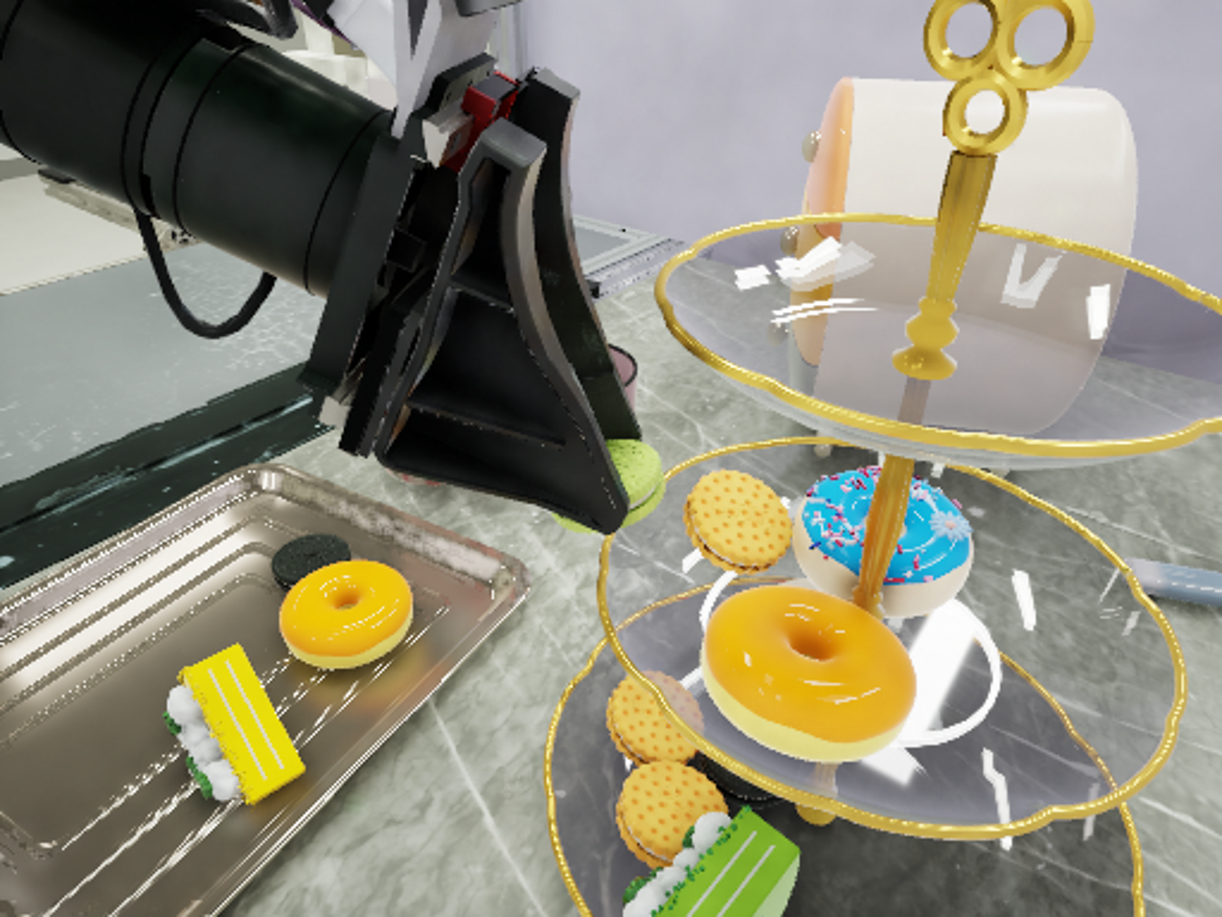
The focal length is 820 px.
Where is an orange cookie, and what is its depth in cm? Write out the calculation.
Position in the image: (729, 514)
Edges: (697, 482), (777, 563)
Size in the image = √((777 - 697)² + (563 - 482)²) = 114 px
Actual size ≈ 4.6 cm
Distance = focal length × actual size / size in the image = 820 × 4.6 / 114 = 33.1 cm
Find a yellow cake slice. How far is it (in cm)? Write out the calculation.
Position in the image: (225, 729)
Edges: (193, 666), (262, 797)
Size in the image = √((262 - 193)² + (797 - 666)²) = 148 px
Actual size ≈ 6.8 cm
Distance = focal length × actual size / size in the image = 820 × 6.8 / 148 = 37.7 cm
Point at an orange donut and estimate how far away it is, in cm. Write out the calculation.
Position in the image: (841, 703)
Edges: (706, 623), (906, 723)
Size in the image = √((906 - 706)² + (723 - 623)²) = 224 px
Actual size ≈ 6.7 cm
Distance = focal length × actual size / size in the image = 820 × 6.7 / 224 = 24.5 cm
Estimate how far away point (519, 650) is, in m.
0.453
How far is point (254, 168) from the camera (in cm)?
20.8
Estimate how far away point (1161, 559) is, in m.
0.526
